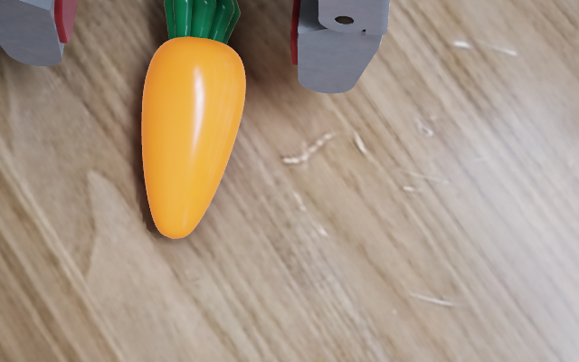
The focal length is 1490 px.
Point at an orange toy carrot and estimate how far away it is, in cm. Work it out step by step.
Pixel: (185, 169)
Opposite edges: (142, 119), (240, 119)
Apparent size = 240 - 142 = 98 px
Physical size: about 3.5 cm
Depth = focal length * physical size / apparent size = 1490 * 3.5 / 98 = 53.2 cm
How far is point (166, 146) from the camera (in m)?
0.52
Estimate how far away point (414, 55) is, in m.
0.56
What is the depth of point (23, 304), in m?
0.55
